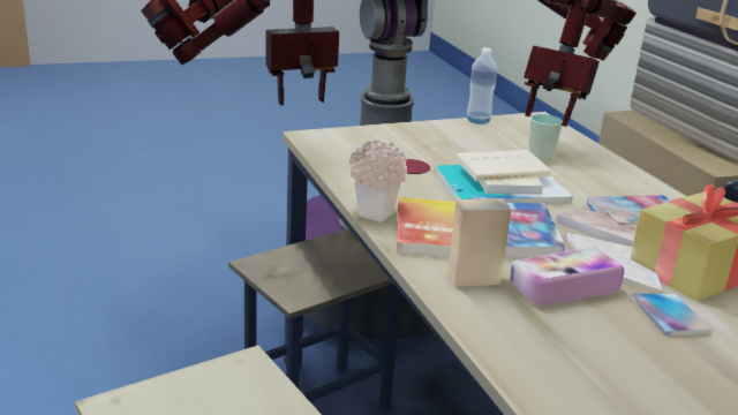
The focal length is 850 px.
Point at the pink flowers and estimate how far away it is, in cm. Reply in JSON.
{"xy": [381, 167], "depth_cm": 167.5}
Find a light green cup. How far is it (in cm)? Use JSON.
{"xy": [544, 149], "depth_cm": 208.2}
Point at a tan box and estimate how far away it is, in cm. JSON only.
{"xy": [467, 256], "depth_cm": 150.4}
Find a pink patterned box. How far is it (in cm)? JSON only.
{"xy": [569, 274], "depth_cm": 148.0}
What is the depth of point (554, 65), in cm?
205.0
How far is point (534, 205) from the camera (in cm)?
181.1
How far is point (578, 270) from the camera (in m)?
1.497
